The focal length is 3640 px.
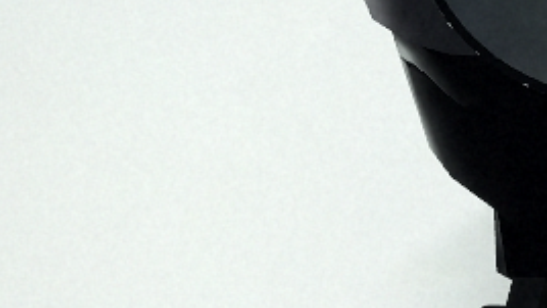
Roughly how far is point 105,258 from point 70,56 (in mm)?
111

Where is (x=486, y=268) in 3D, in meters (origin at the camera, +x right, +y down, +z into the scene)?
(0.075, 0.040, 1.274)

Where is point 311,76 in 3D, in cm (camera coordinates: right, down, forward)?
(1.4, -2.9, 135.5)

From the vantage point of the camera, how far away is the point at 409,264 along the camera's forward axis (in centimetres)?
127.9

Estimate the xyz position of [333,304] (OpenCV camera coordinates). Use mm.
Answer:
(21, 53, 1267)

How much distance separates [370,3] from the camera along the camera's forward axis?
0.914 metres

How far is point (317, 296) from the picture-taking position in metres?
1.271

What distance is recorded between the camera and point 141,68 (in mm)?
1367

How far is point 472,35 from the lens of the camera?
76.7cm

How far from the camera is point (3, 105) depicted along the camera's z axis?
1358 mm

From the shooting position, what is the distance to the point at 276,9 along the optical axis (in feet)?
4.544

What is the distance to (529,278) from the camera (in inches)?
37.18

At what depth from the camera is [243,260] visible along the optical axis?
1.287 meters
